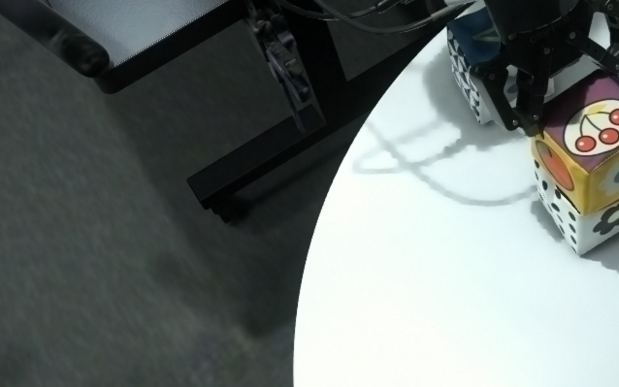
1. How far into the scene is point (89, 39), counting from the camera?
About 1.14 m
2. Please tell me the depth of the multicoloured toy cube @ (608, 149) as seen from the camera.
About 0.85 m
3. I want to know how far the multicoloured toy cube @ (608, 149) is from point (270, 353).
About 1.05 m
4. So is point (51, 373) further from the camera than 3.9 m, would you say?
No
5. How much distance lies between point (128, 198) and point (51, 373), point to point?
About 0.36 m
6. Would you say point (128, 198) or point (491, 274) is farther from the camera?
Point (128, 198)
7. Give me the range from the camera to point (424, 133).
About 1.08 m
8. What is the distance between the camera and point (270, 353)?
About 1.81 m
